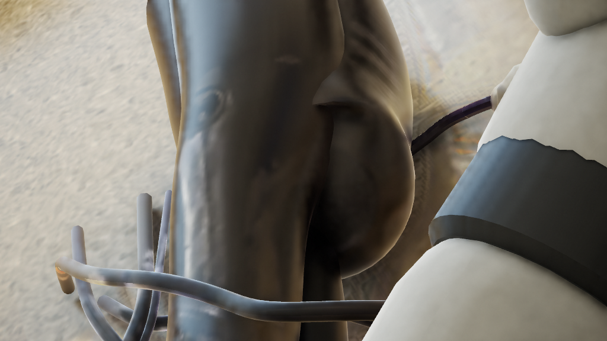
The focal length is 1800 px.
In this photo, of point 263,277 and point 390,68, the more distant one is point 390,68.
Point 478,309 and point 254,25 differ in depth, and the closer of them is point 478,309.
Straight-line distance, point 478,309 to point 213,164: 15 in.
Looking at point 577,105 and point 191,167, what sits nearer the lens is point 577,105.
